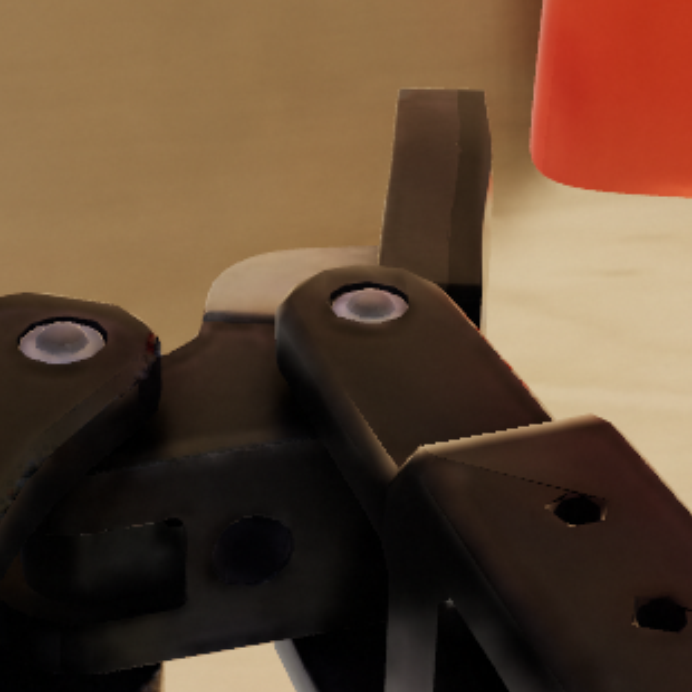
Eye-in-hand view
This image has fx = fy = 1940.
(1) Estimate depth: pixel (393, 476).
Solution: 10.5 centimetres
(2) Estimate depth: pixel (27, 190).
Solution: 28.1 centimetres
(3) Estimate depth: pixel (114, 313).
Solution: 12.1 centimetres
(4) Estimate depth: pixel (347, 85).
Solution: 26.0 centimetres
